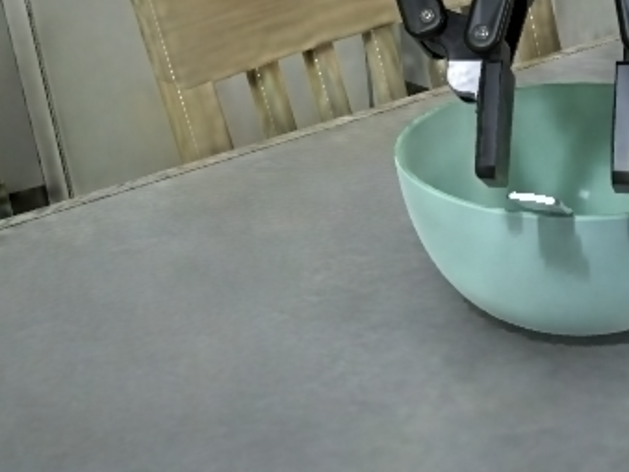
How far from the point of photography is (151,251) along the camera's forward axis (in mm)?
501

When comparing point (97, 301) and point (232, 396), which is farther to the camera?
point (97, 301)

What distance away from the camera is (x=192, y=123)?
2.100 ft

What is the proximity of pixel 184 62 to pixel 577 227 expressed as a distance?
377 mm

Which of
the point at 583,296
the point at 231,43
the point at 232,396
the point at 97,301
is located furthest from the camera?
the point at 231,43

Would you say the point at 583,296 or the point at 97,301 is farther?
the point at 97,301

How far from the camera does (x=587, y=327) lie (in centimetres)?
36.0

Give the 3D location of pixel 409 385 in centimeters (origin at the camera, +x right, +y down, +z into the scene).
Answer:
(3.7, 5.8, 37.2)

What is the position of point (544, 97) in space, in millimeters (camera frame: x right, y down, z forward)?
(111, -67, 450)

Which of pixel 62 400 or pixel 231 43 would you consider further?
pixel 231 43

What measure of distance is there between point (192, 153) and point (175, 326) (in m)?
0.233

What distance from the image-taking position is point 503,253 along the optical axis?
1.119 feet

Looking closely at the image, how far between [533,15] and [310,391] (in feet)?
1.908

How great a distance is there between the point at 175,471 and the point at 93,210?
24.7 centimetres

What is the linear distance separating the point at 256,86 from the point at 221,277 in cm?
25.3

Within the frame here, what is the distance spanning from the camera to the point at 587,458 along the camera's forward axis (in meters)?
0.323

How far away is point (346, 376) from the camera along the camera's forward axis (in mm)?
382

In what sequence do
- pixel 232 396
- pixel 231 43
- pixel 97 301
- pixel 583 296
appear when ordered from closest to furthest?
1. pixel 583 296
2. pixel 232 396
3. pixel 97 301
4. pixel 231 43

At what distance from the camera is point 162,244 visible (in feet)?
1.664

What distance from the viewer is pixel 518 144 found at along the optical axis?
45.6cm

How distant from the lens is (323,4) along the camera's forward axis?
71.4 cm

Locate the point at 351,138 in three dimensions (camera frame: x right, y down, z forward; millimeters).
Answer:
(24, -64, 618)

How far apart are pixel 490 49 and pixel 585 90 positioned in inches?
6.88
